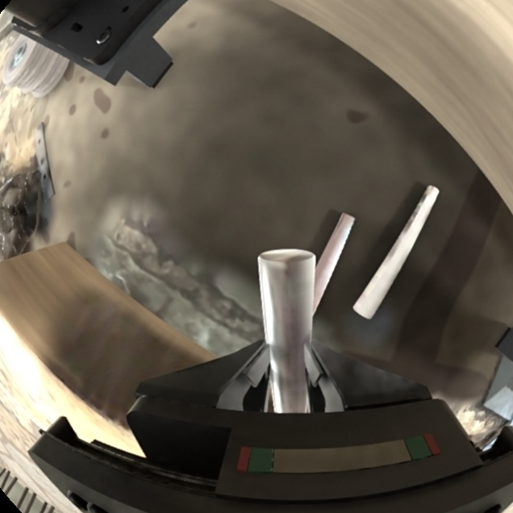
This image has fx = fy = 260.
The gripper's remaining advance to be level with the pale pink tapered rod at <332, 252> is 13.9 centimetres.
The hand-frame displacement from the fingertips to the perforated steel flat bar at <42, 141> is 37.4 centimetres left, 19.0 centimetres up and 14.6 centimetres forward.
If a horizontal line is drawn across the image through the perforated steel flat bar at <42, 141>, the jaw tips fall below it.
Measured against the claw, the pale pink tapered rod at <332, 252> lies right.
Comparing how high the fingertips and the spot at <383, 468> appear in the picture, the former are higher.
